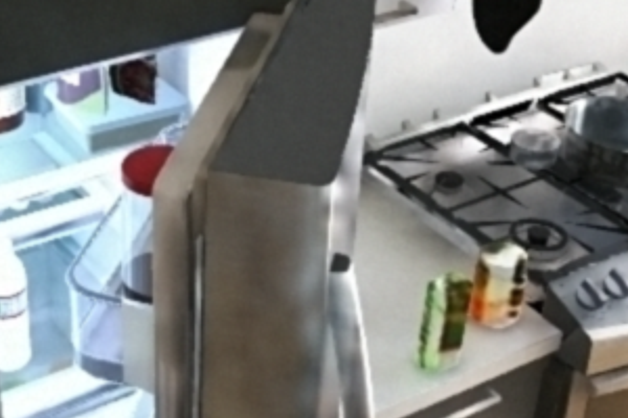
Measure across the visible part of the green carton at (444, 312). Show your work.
True span ≈ 18.4 cm
Endpoints: (433, 375), (453, 271)
Apparent span = √((453 - 433)² + (375 - 271)²) = 106 px
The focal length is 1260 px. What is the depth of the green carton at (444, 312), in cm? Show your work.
Distance from the camera = focal length · true span / apparent span = 1260 · 18.4 / 106 = 218.7 cm
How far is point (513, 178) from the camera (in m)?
2.673
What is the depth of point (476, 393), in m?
2.182
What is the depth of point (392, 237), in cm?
246.5
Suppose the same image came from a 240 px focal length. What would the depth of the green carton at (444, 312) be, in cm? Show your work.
Distance from the camera = focal length · true span / apparent span = 240 · 18.4 / 106 = 41.7 cm
